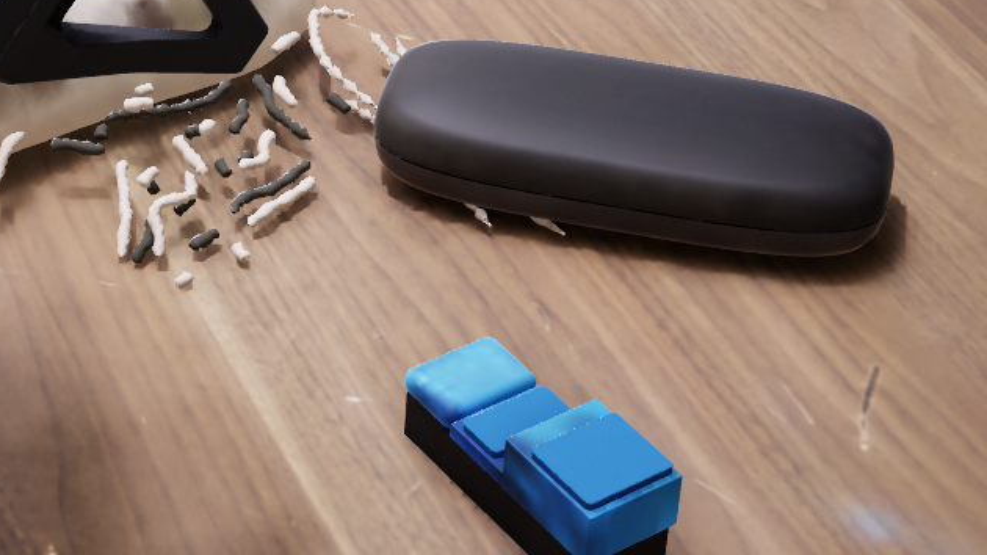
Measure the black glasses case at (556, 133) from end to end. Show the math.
Actual size: about 15.9 cm
Edges: (377, 104), (890, 189)
Apparent size = sqrt((890 - 377)^2 + (189 - 104)^2) = 520 px
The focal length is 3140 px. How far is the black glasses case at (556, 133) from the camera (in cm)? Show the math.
Depth = focal length * actual size / apparent size = 3140 * 15.9 / 520 = 96.0 cm
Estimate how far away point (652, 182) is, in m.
0.949
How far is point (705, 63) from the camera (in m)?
1.050
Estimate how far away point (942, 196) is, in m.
0.994
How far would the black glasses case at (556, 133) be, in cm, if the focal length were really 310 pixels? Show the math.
Depth = focal length * actual size / apparent size = 310 * 15.9 / 520 = 9.5 cm
